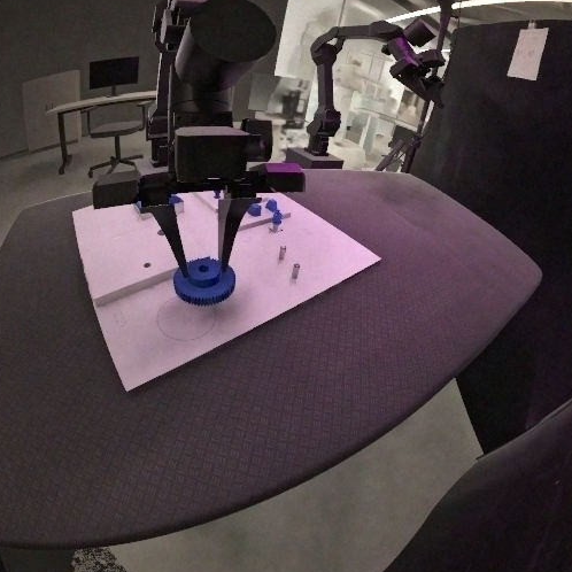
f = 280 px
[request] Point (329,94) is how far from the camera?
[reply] 729 millimetres
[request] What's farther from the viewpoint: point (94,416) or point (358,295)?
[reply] point (358,295)
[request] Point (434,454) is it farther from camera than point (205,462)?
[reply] yep
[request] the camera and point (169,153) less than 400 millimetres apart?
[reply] yep
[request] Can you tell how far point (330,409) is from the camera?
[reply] 234 millimetres
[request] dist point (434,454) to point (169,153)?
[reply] 1239 millimetres
